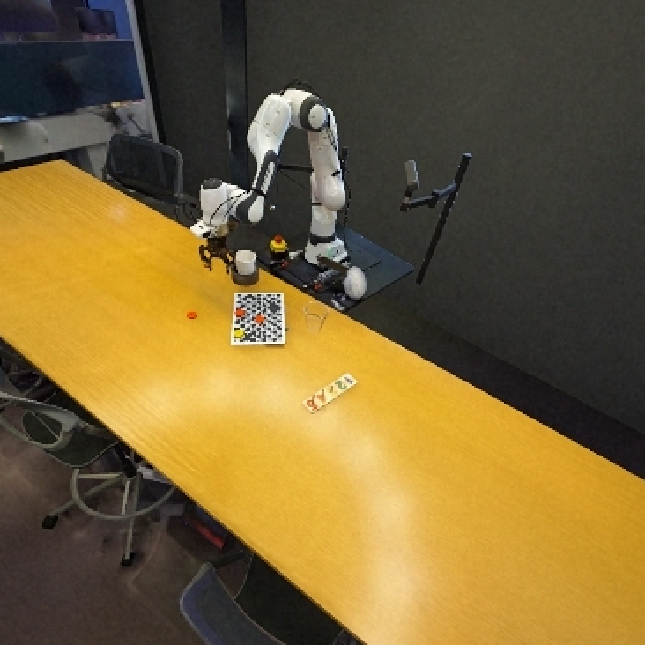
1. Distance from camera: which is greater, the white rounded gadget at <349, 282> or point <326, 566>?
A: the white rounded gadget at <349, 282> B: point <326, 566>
A
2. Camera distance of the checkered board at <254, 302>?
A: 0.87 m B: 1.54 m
B
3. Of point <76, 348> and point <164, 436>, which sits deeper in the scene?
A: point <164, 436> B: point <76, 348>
B
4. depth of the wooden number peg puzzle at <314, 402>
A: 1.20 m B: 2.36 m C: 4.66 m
A
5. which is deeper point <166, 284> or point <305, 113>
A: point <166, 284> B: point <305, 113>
A
